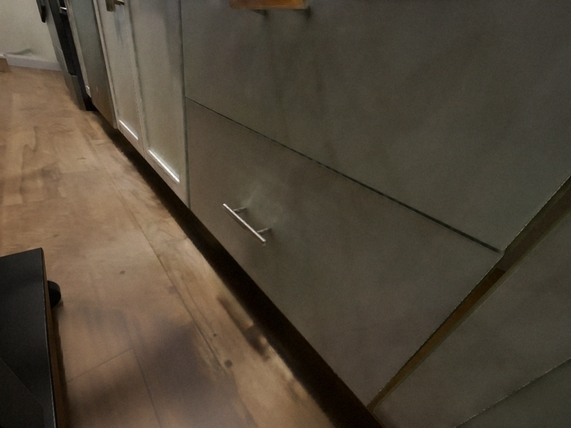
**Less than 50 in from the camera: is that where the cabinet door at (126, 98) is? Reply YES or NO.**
YES

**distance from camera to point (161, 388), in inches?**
~16 in

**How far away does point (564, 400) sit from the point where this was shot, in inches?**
~7 in

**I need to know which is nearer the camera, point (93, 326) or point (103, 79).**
Point (93, 326)

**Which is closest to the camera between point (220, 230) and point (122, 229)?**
Point (220, 230)

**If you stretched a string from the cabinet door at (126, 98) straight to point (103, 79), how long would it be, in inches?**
~13 in

